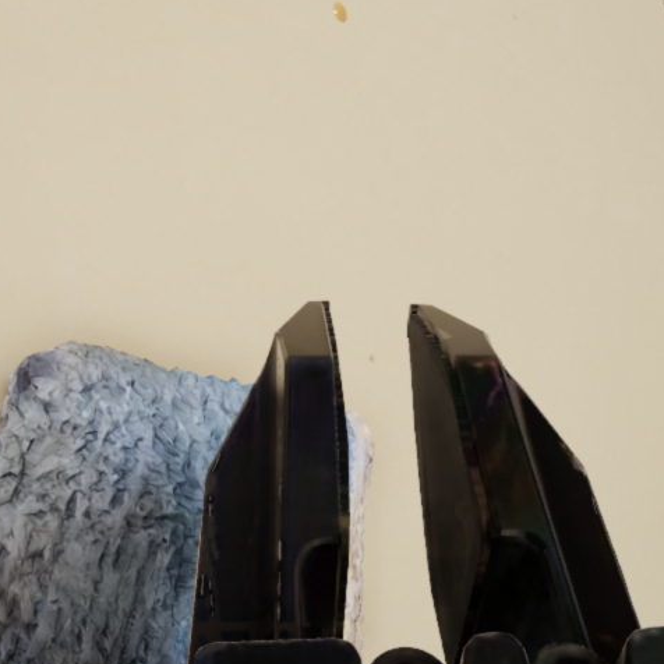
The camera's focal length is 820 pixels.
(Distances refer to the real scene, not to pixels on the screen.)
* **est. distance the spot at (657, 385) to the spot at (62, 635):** 37.4 cm
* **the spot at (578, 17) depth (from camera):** 45.9 cm
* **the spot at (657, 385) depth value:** 46.5 cm
